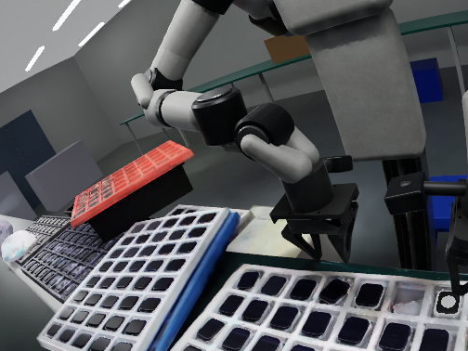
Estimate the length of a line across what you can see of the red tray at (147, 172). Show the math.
True size ≈ 46.5 cm
Opposite edges: (72, 213), (183, 146)
Apparent size = √((183 − 72)² + (213 − 146)²) = 130 px
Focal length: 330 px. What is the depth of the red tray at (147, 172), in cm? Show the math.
Depth = focal length × true size / apparent size = 330 × 46.5 / 130 = 118.0 cm
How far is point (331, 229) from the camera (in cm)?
36.2
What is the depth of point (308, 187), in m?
0.36
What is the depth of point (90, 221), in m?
1.07
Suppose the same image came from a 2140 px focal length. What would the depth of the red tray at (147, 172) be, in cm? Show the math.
Depth = focal length × true size / apparent size = 2140 × 46.5 / 130 = 765.5 cm
